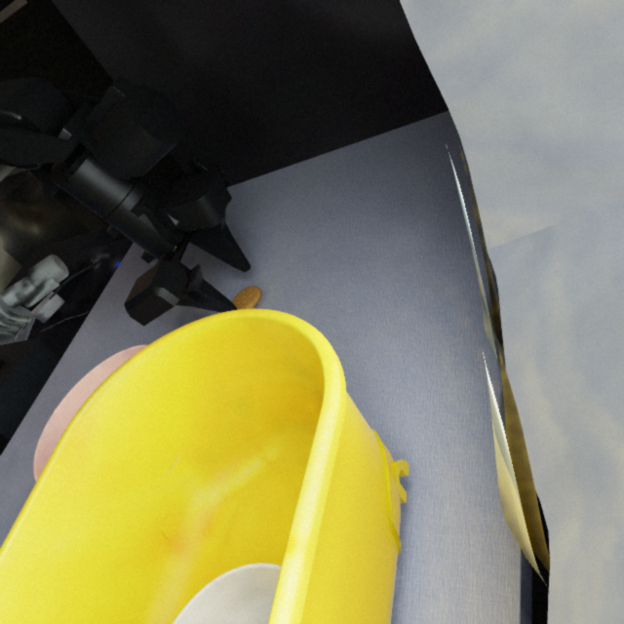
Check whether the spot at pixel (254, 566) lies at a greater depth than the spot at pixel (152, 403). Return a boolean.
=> false
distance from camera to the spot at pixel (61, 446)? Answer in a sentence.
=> The depth of the spot at pixel (61, 446) is 38 centimetres.
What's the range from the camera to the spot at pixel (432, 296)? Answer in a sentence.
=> In this image, the depth of the spot at pixel (432, 296) is roughly 50 centimetres.
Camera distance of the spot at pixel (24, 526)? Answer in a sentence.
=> The image puts the spot at pixel (24, 526) at a depth of 35 centimetres.
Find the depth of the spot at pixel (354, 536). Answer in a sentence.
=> The spot at pixel (354, 536) sits 29 centimetres from the camera.
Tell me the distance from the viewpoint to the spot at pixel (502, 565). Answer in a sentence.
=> The spot at pixel (502, 565) sits 33 centimetres from the camera.
